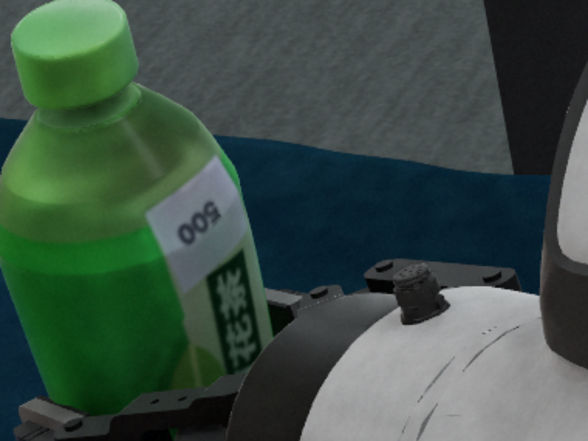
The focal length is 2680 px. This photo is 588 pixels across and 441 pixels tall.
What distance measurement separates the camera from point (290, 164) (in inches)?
41.35

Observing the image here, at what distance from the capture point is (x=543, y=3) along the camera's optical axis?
1.16m

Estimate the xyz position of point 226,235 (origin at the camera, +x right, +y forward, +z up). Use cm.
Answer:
(-1.7, 69.7, -0.4)

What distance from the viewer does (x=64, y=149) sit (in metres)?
0.68

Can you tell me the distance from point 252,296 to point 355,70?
5.989 feet

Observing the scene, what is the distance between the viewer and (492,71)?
97.78 inches

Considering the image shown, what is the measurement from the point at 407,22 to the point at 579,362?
2.09 metres

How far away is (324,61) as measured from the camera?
255.5 cm

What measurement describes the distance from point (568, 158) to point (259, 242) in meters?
0.50

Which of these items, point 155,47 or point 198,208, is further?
point 155,47

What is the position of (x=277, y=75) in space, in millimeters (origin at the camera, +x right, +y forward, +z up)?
(-15, 2551, 138)

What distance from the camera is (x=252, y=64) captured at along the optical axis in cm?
257.6

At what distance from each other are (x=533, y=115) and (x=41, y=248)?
54.8 centimetres

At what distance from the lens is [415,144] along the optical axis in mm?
2410

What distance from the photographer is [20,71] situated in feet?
2.22

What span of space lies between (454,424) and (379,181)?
0.50 meters

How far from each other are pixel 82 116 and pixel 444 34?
6.179 ft

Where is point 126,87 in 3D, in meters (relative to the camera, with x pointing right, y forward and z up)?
(-0.043, 0.680, 0.034)

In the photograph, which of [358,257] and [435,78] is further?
[435,78]

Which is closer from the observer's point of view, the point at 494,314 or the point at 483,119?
the point at 494,314

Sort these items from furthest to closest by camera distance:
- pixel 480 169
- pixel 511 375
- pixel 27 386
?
pixel 480 169 → pixel 27 386 → pixel 511 375

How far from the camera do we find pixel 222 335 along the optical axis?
2.315 ft

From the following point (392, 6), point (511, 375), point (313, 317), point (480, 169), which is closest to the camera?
point (511, 375)
